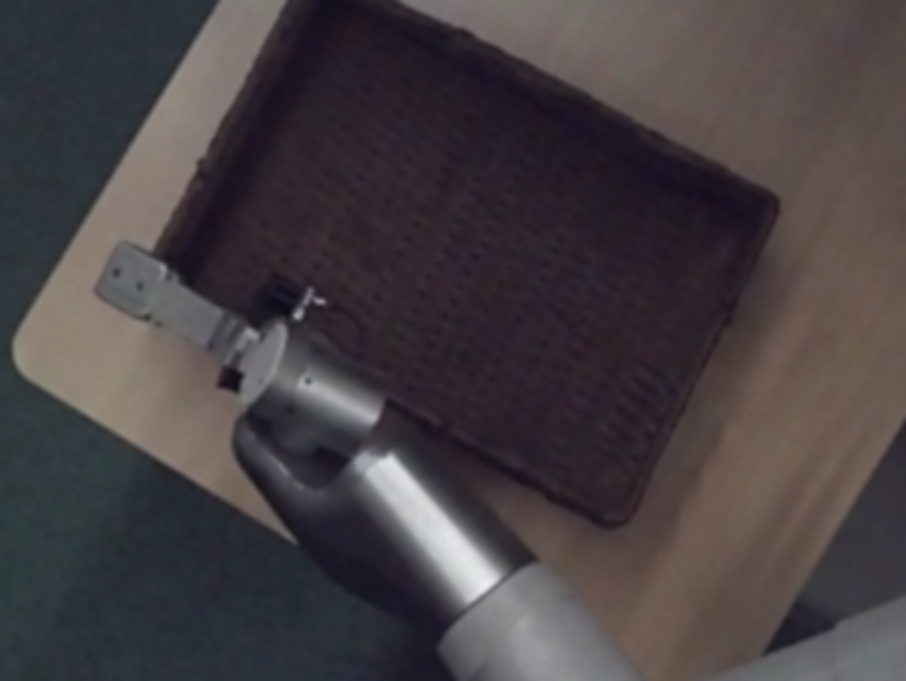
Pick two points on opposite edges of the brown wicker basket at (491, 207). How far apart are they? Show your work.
Physical span ≈ 40.0 cm
Opposite edges: (225, 115), (704, 369)
Span in the image = √((704 − 225)² + (369 − 115)²) = 542 px
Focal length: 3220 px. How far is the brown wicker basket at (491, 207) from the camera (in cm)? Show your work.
Distance = focal length × physical span / span in the image = 3220 × 40.0 / 542 = 237.6 cm
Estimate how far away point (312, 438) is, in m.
2.045
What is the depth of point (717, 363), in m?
2.391
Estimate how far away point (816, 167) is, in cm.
239.7
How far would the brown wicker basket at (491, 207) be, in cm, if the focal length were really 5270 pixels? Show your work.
Distance = focal length × physical span / span in the image = 5270 × 40.0 / 542 = 388.9 cm
